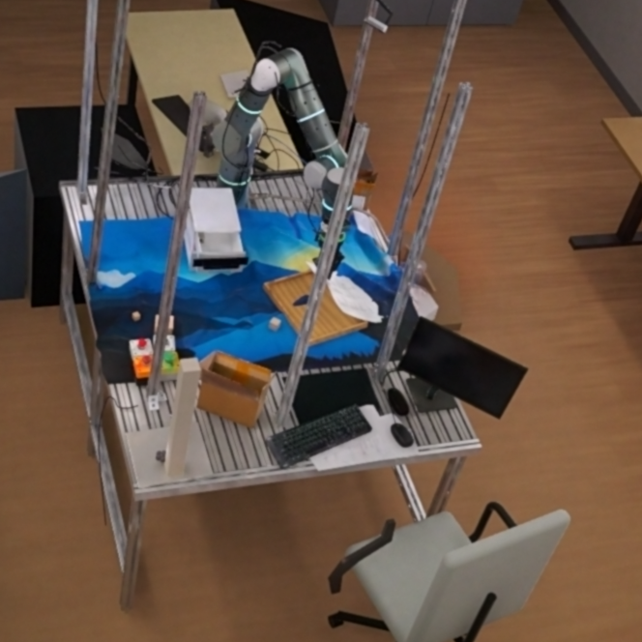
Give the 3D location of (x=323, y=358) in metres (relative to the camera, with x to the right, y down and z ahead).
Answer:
(0.009, 0.132, 4.413)

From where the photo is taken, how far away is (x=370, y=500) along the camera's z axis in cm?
495.7

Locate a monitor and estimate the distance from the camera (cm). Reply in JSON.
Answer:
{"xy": [473, 373], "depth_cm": 419.0}

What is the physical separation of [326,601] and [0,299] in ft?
6.405

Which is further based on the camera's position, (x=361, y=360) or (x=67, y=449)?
(x=67, y=449)

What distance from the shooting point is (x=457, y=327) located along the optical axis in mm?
5718

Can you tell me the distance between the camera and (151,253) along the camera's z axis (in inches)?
182.24

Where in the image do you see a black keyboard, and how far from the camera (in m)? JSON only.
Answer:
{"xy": [331, 435], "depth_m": 4.145}

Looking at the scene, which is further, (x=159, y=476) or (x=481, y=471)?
(x=481, y=471)

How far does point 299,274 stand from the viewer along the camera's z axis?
15.289 ft

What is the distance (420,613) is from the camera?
3833 mm

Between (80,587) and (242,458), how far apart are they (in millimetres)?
892

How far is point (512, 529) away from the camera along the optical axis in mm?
3742

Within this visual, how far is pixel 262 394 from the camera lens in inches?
158.10

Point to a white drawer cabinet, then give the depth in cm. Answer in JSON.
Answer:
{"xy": [224, 234], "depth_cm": 461.9}

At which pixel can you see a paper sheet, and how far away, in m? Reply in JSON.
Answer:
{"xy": [346, 302], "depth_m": 4.558}

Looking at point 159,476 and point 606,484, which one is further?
point 606,484

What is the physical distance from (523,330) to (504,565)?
7.145ft

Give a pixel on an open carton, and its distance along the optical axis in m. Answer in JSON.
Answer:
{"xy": [235, 383], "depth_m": 4.014}

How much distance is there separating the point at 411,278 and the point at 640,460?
1878mm

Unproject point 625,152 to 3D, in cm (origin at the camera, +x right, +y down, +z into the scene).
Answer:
(139.6, -77.5, 570.9)

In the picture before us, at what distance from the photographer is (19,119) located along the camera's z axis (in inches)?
206.02
